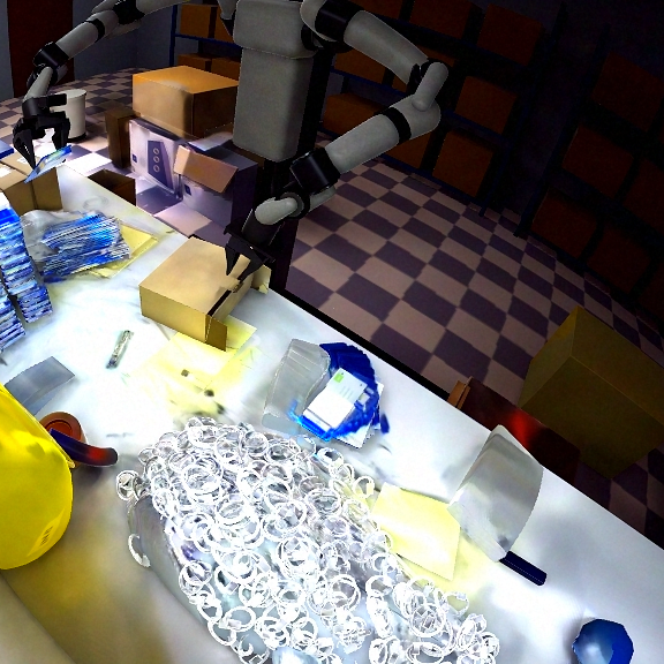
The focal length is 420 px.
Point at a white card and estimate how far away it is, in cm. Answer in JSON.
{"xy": [348, 390], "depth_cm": 80.1}
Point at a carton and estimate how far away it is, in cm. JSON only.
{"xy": [601, 391], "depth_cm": 140.6}
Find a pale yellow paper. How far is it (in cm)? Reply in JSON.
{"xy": [436, 550], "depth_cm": 62.3}
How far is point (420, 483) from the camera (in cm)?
71.7
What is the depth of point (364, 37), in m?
0.62
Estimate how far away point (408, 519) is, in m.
0.66
